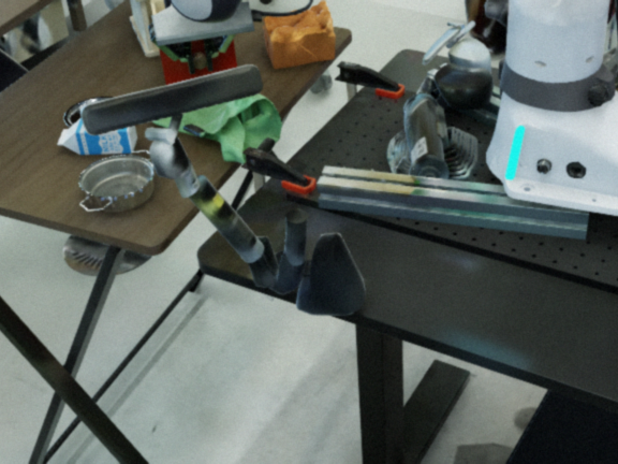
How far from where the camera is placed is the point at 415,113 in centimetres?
131.8

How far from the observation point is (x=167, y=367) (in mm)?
2058

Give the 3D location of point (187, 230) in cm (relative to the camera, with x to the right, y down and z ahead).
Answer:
(-29.8, -0.4, 241.6)

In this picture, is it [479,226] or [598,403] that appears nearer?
[598,403]

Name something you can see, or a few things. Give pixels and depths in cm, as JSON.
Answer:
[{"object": "dark grey cylinder", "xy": [427, 118], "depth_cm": 130.6}, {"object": "orange-brown block", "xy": [284, 40], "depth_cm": 154.6}, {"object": "silver pot", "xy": [103, 183], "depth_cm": 135.3}]

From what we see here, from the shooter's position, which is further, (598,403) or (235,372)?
(235,372)

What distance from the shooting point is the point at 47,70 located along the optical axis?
1.621 metres

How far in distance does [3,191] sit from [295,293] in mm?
472

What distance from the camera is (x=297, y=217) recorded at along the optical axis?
1.035m

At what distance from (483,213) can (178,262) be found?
1244 millimetres

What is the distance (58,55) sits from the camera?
1.660m

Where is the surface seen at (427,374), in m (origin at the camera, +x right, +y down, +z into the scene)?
(0.238, 0.286, 1.969)

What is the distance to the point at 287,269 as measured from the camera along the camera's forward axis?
106.9 centimetres

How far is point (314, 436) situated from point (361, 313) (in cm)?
84.5

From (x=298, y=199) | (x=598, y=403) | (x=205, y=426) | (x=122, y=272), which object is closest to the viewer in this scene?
(x=598, y=403)

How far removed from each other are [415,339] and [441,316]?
4.1 cm

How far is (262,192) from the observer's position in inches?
51.33

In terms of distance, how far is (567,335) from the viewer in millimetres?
1057
